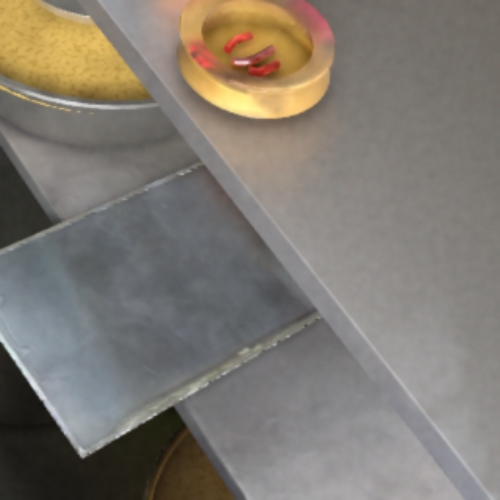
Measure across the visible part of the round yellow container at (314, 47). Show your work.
Real size ≈ 14.9 cm
Edges: (176, 59), (333, 59)
Size in the image = 333 - 176 = 157 px
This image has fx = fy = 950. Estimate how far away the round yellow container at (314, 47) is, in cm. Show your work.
Depth = focal length × real size / size in the image = 950 × 14.9 / 157 = 90.2 cm
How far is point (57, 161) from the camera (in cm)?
137.8
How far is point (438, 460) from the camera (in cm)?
77.0
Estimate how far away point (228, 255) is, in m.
1.347
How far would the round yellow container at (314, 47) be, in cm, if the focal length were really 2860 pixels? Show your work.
Depth = focal length × real size / size in the image = 2860 × 14.9 / 157 = 271.4 cm
